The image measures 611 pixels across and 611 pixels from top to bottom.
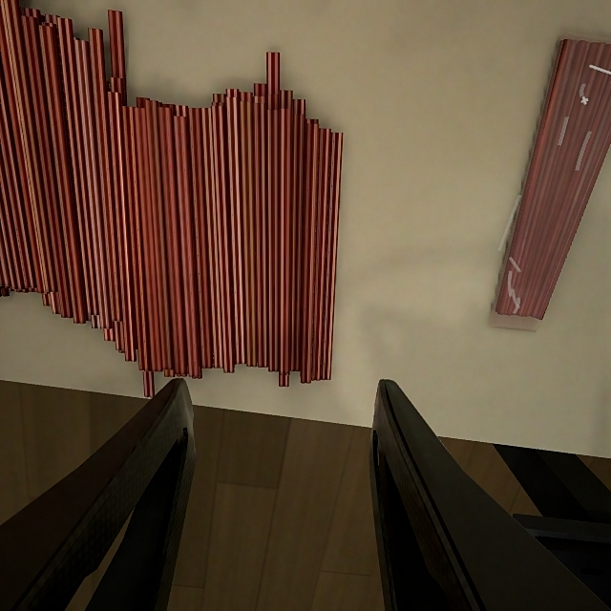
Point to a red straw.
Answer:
[48,37]

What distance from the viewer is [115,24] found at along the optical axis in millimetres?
170

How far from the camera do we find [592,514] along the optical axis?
1.036 ft

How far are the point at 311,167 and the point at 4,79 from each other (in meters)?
0.136

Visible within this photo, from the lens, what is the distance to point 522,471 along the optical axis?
399 mm

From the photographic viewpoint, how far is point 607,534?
0.273 m

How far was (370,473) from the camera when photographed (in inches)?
3.92

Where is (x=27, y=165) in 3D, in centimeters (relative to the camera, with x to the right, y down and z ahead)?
(-12.5, -6.3, 18.0)

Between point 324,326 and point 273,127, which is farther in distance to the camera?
point 324,326

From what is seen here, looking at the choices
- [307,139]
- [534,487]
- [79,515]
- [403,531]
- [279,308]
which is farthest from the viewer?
[534,487]

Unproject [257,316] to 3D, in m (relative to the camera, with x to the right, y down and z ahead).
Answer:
(-0.025, 0.006, 0.210)

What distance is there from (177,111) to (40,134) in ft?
0.196

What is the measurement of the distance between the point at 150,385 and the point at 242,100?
15.6 cm

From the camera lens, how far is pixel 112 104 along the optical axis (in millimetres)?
175

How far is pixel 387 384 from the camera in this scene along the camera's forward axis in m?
0.099

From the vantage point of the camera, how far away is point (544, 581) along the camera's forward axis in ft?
0.164

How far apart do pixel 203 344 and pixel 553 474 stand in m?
0.336

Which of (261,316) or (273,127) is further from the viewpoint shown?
(261,316)
